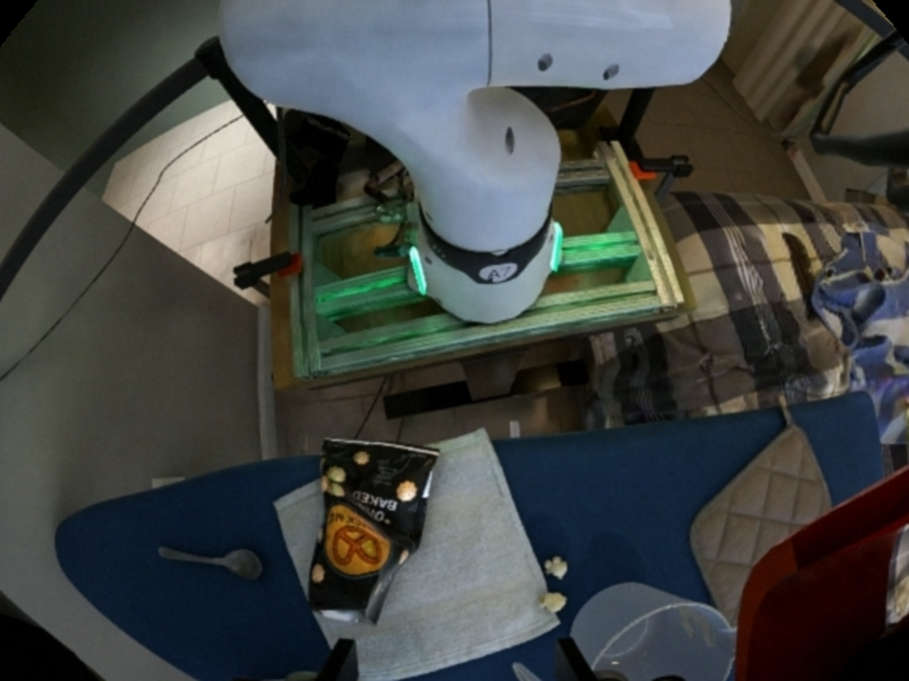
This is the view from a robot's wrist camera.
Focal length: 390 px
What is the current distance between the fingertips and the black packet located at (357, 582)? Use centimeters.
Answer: 12.9 centimeters
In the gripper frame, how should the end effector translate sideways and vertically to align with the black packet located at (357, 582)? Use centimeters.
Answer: left by 7.2 centimeters; down by 1.3 centimeters
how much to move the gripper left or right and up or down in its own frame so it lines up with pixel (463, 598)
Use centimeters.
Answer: right by 0.8 centimeters; down by 6.3 centimeters
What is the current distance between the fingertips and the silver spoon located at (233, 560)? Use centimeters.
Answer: 33.2 centimeters
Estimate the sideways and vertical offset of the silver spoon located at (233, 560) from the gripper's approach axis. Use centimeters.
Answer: left by 24.8 centimeters; down by 5.4 centimeters
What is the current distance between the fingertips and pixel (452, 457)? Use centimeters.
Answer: 22.3 centimeters
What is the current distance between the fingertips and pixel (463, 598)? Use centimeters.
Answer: 20.6 centimeters
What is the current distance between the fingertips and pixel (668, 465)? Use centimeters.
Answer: 29.9 centimeters
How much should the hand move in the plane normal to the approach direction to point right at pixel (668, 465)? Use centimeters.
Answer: right by 21.7 centimeters; up by 6.0 centimeters
